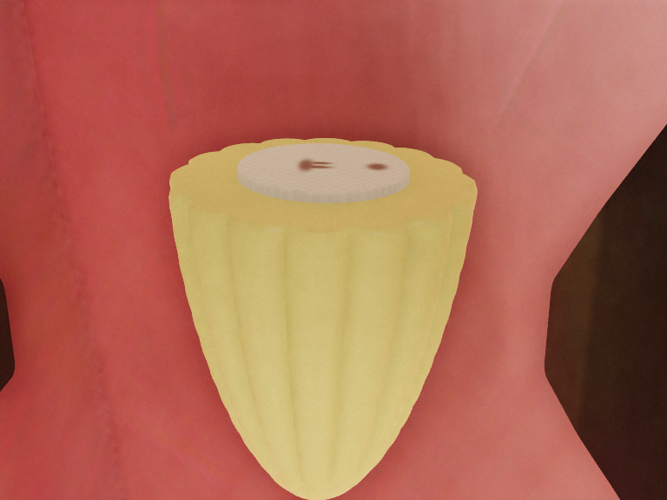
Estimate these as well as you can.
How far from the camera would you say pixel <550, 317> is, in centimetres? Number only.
9.1
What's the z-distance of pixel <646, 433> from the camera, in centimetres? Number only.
6.5
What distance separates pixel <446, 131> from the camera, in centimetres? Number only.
10.2
